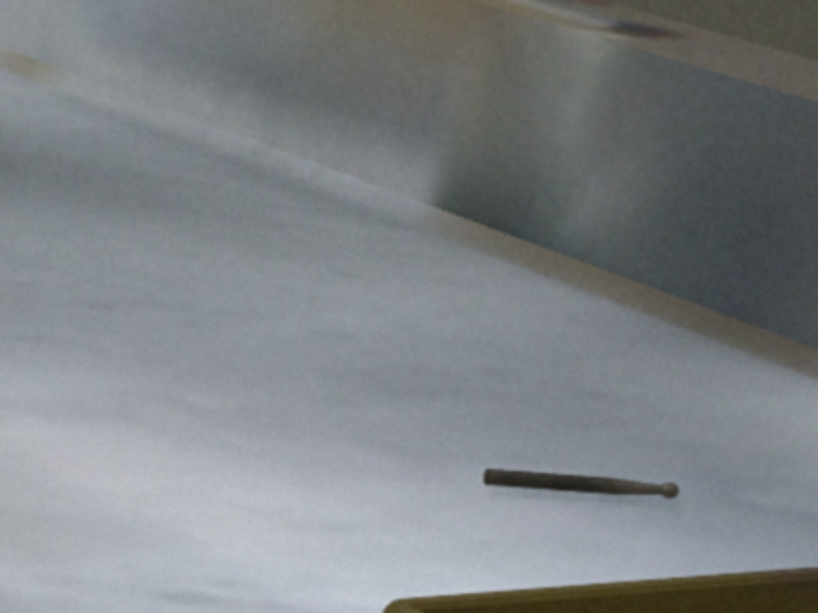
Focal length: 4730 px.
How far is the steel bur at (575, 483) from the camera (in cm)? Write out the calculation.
Real size ≈ 2.3 cm
Opposite edges: (483, 476), (679, 491)
Size in the image = √((679 - 483)² + (491 - 476)²) = 197 px
Depth = focal length × real size / size in the image = 4730 × 2.3 / 197 = 55.2 cm
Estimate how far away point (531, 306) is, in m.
0.656
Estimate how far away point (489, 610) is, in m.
0.385
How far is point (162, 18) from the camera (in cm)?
79.1
